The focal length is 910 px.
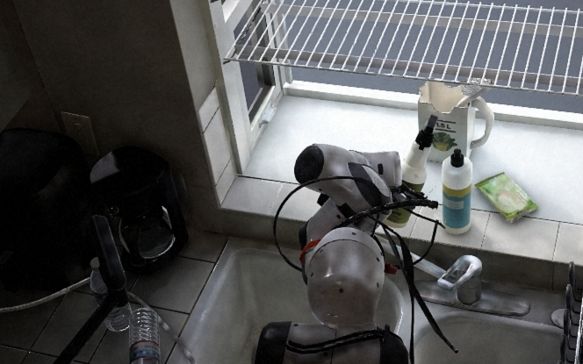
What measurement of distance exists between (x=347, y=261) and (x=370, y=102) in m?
1.060

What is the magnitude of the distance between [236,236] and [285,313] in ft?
0.735

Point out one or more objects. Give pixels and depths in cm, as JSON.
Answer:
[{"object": "black appliance", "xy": [127, 187], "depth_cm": 189.3}, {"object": "dish soap bottle", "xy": [458, 217], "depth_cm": 188.4}, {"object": "green packet", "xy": [496, 188], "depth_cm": 197.7}]

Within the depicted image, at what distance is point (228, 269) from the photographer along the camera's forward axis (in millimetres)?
2047

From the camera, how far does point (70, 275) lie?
79.09 inches

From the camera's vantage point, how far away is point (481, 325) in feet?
6.162

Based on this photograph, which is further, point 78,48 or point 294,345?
point 78,48

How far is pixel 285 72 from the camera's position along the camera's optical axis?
230.7 centimetres

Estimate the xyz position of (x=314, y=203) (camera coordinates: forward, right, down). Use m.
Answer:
(2.038, 0.052, 0.049)

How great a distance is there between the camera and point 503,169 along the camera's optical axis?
204.4 cm

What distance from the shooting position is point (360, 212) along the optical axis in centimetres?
150.5

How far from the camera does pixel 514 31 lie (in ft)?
6.241

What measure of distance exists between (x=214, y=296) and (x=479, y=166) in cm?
66.7

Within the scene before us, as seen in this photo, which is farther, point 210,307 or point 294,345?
point 210,307

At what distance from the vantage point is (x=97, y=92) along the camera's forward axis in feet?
6.324

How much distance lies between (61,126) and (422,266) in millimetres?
861

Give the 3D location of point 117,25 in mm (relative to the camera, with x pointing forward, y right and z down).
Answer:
(1776, -340, -305)

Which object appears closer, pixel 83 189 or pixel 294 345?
pixel 294 345
